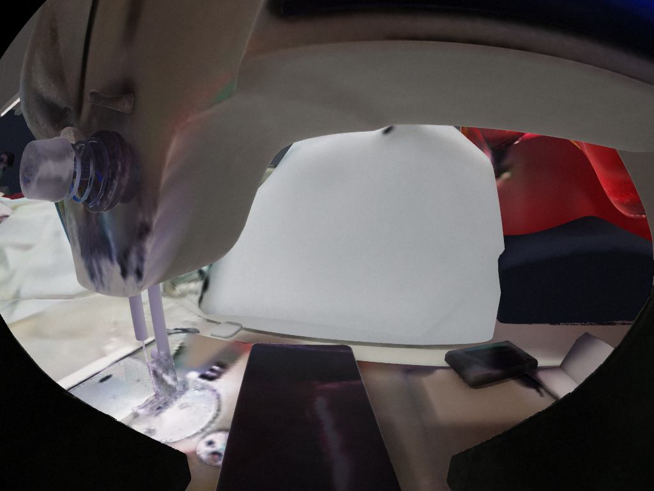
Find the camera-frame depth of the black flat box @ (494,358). 18.2 centimeters.
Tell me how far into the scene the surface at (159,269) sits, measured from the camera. 10.0 centimeters.
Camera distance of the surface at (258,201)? 27.0 centimeters.
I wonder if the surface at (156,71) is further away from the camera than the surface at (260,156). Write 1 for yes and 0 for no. 0
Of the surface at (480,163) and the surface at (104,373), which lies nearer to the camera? The surface at (104,373).
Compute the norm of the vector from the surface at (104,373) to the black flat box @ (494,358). 26.3 centimeters.
